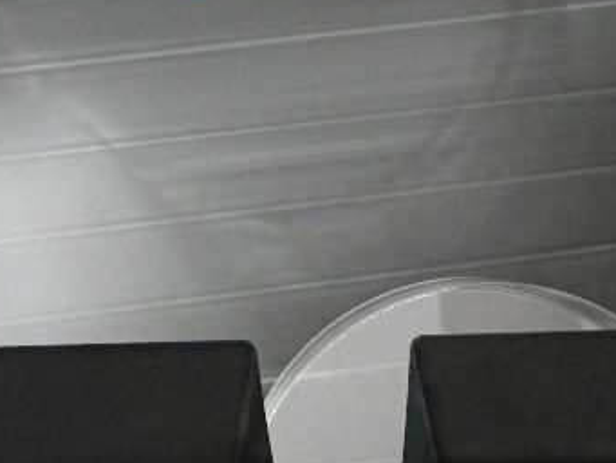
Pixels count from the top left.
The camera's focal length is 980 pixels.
The surface at (398, 118) closer than 0.082m to the lens?
No
Please tell me the depth of the surface at (535, 44) as seen from the camera. (in meters)
Roughly 0.189m
What's the distance to the surface at (85, 55) from the camera position in meters?
Roughly 0.183m
